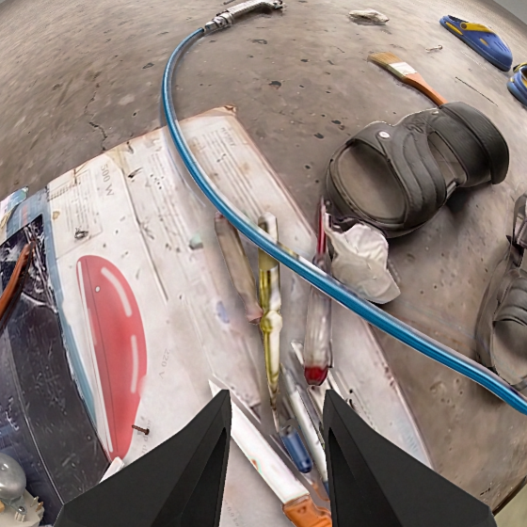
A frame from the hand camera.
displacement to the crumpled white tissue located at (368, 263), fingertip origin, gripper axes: Right by 0.057 metres; up by 0.029 metres; forward by 0.087 metres.
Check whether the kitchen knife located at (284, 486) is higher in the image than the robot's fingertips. No.
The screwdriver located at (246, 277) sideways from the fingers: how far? Left by 0.020 metres.
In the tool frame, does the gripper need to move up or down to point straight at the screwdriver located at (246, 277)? Up.
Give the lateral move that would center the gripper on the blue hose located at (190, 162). Left by 0.067 metres.
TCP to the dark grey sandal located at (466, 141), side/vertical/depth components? Right by 0.144 metres; up by 0.124 metres; forward by 0.118 metres.
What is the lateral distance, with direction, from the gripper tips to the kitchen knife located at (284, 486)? Right by 0.008 metres.
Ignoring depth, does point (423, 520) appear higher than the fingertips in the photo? No.
